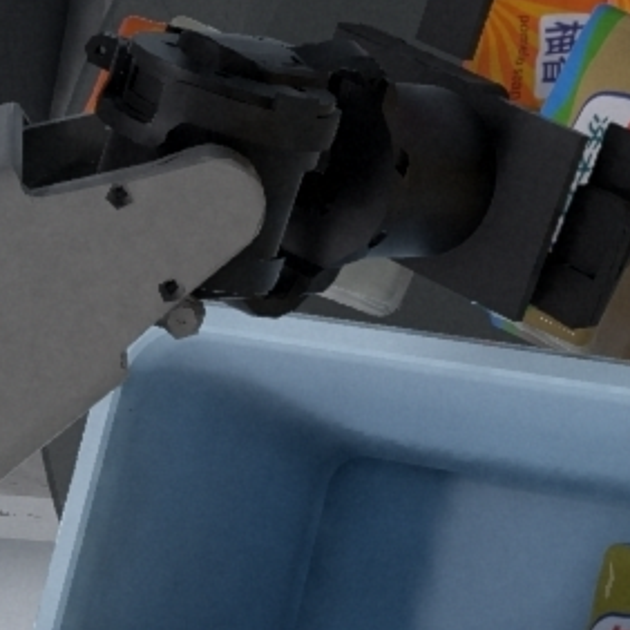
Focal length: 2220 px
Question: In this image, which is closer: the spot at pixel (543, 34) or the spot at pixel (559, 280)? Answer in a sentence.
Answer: The spot at pixel (559, 280) is in front.

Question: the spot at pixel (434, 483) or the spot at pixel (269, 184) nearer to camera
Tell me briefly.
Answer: the spot at pixel (269, 184)

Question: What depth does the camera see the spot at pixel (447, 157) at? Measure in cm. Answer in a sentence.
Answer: The depth is 69.9 cm.

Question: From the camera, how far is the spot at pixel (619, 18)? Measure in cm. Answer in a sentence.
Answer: I'd say 86.0 cm.

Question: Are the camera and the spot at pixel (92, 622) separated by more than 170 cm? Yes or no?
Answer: no

